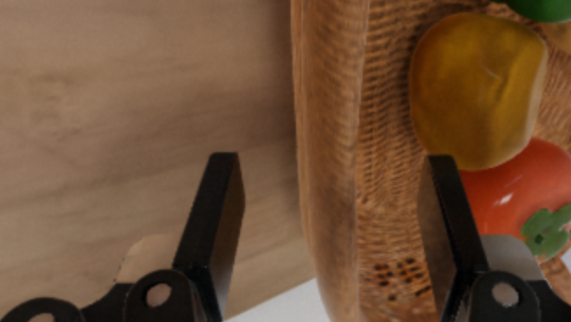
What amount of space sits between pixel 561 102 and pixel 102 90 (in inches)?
11.59

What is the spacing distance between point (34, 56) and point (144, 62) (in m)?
0.03

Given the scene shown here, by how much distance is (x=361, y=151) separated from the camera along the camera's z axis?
0.23 metres

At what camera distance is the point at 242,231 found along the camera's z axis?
0.751 feet

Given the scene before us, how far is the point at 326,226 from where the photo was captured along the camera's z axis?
133 mm

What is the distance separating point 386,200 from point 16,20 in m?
0.21

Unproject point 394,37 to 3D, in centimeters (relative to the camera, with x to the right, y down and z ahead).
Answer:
(5.0, -5.7, 19.1)

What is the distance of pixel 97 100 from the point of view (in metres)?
0.15

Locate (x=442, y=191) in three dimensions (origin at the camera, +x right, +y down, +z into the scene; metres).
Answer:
(0.038, 0.007, 0.102)

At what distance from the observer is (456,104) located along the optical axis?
0.18 metres

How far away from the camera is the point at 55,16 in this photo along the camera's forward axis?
0.429 feet

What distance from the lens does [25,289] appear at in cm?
18.3

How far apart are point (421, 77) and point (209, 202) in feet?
0.40

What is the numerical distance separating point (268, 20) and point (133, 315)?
0.12 meters

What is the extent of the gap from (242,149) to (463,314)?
0.13 m

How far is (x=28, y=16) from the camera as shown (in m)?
0.13

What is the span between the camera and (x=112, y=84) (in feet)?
0.49

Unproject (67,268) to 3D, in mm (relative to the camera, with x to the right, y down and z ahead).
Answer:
(-83, 40, 187)
